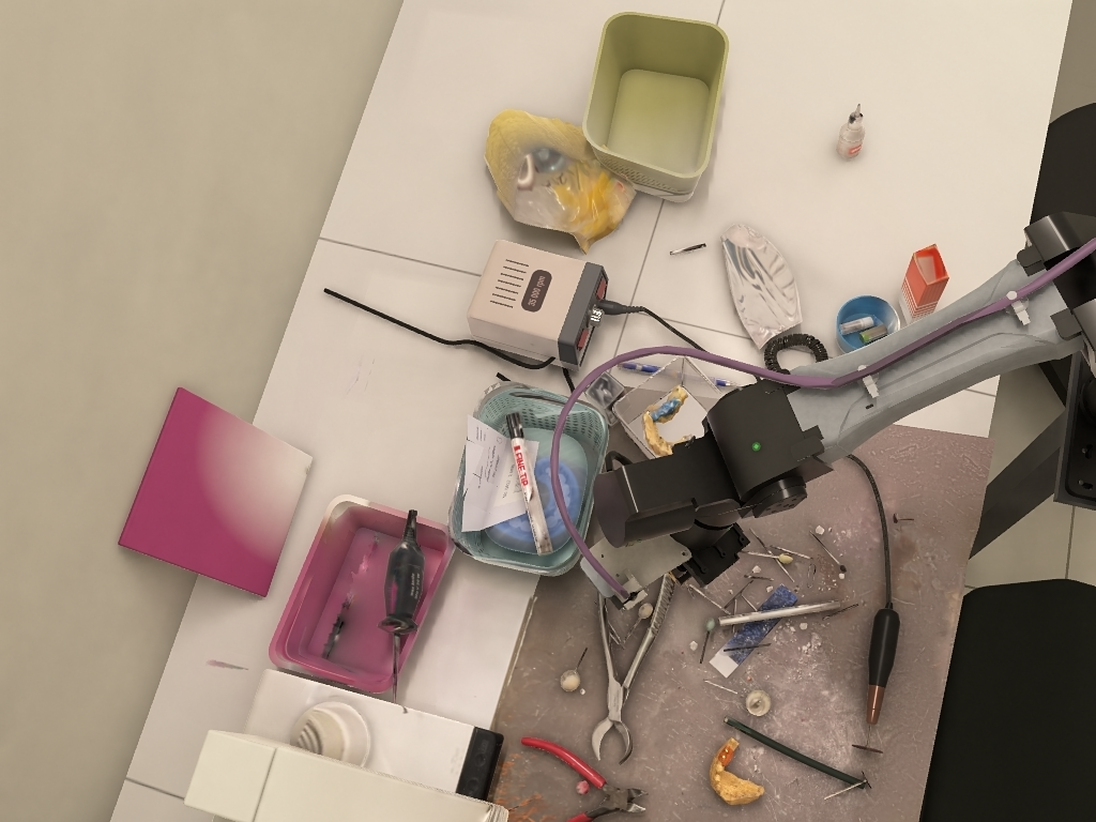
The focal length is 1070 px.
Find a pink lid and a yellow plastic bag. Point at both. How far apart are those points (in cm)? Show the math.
Pink lid: at (245, 475), depth: about 104.9 cm
Yellow plastic bag: at (551, 154), depth: about 114.2 cm
Offset across the image: about 45.2 cm
Depth offset = 114.2 - 104.9 = 9.3 cm
Straight-line distance = sqrt(offset across the image^2 + depth offset^2) = sqrt(45.2^2 + 9.3^2) = 46.1 cm
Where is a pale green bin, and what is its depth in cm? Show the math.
Pixel: (666, 103)
Opposite edges: (637, 189), (668, 17)
Span in the image = sqrt((668 - 637)^2 + (189 - 17)^2) = 175 px
Real span: about 19.1 cm
Depth = focal length * real span / span in the image = 1070 * 19.1 / 175 = 116.8 cm
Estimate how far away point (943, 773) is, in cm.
116.4
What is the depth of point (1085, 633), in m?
1.20
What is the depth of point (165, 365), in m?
0.95
